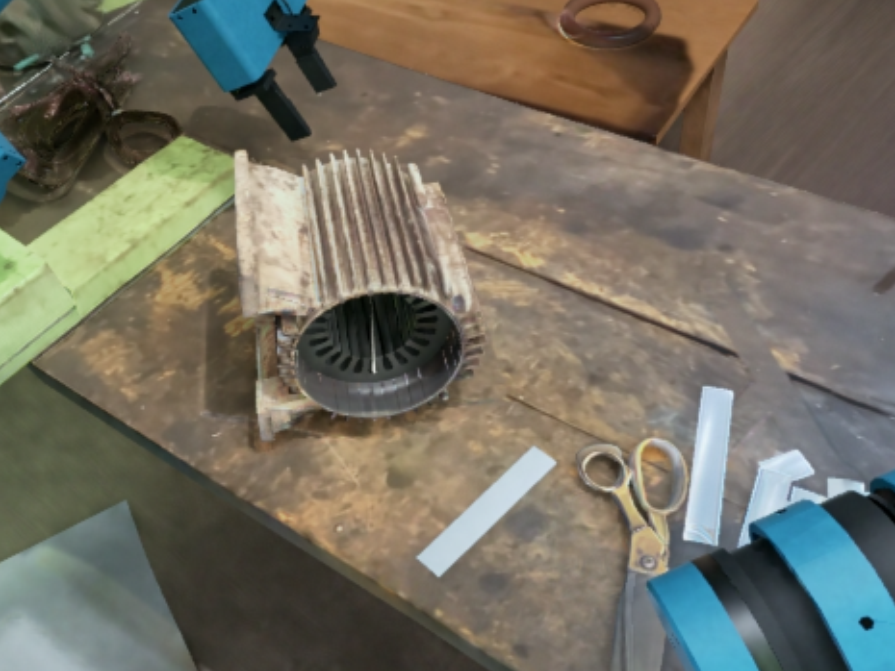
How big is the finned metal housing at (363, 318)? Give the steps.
Real size ≈ 22.2 cm
Endpoints: (341, 160), (378, 416)
Size in pixels = √((378 − 341)² + (416 − 160)²) = 259 px
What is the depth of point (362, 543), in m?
0.732
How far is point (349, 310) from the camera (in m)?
0.825
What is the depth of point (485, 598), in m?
0.687
